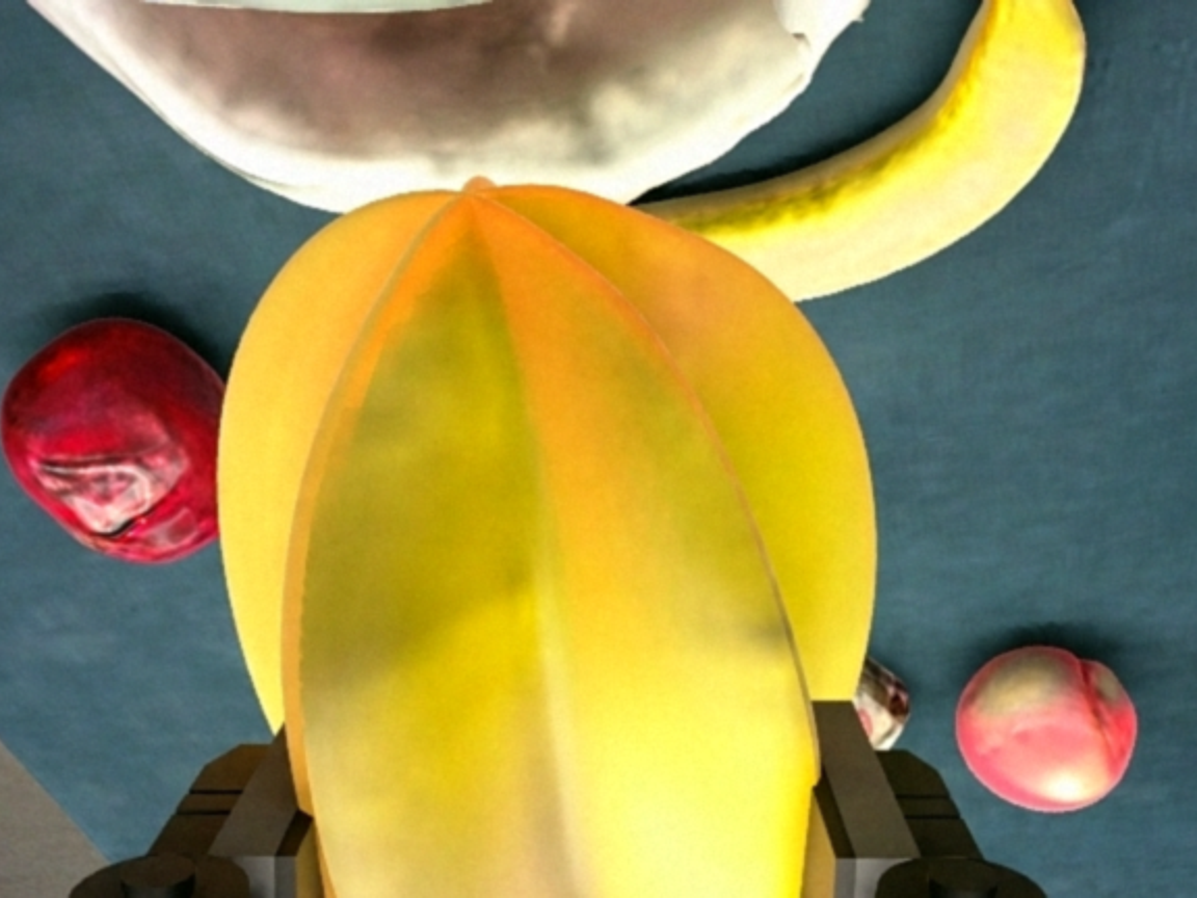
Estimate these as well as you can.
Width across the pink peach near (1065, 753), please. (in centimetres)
Best guess: 7.2 centimetres.
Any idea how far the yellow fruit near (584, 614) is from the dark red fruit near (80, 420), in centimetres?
I'd say 41.2 centimetres.
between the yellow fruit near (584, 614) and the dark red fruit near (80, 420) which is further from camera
The dark red fruit.
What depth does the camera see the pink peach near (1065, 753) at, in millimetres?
631 millimetres from the camera.
